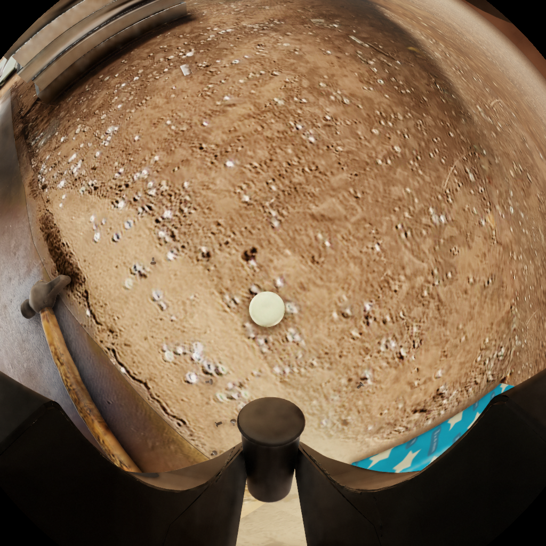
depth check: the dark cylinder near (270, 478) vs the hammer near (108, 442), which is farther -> the hammer
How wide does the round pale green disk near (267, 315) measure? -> ~1.4 inches
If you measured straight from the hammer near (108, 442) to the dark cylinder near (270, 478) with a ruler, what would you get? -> ~9.2 inches
